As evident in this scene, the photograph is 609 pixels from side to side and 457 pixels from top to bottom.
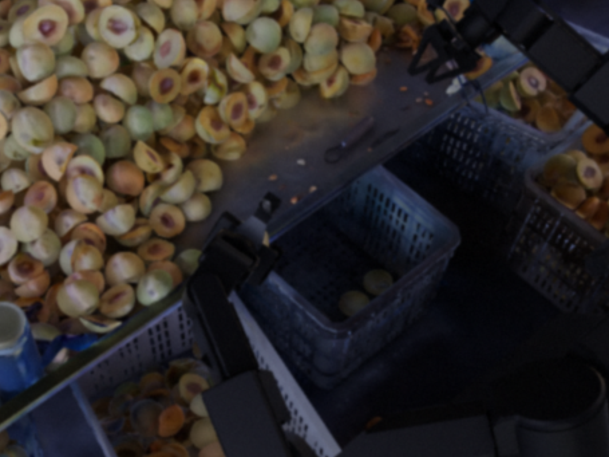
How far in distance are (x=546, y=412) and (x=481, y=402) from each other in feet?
0.279

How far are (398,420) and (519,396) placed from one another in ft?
0.491

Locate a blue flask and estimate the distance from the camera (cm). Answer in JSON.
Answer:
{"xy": [12, 365], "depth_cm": 124.2}

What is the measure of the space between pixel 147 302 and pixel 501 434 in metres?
0.623

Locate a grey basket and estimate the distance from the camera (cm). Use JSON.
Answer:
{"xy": [332, 357], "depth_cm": 171.5}

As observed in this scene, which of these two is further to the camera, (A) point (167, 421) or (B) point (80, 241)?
(A) point (167, 421)

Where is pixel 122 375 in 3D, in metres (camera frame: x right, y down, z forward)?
(-0.385, 0.310, 1.785)

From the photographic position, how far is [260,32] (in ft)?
5.559

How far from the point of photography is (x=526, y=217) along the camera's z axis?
1.932 m

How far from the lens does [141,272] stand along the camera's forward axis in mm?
1454

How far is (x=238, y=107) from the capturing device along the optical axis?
1.675 metres

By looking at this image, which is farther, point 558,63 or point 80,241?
point 558,63

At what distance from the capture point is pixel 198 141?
166.3 centimetres

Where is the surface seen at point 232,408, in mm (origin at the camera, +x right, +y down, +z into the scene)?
(-95, 236, 1119)

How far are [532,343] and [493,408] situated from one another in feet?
2.012

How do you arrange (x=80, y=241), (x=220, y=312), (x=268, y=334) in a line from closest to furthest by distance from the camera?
(x=220, y=312) < (x=80, y=241) < (x=268, y=334)

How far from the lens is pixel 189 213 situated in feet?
5.161

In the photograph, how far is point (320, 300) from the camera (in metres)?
1.960

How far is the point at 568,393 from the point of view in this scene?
1050 millimetres
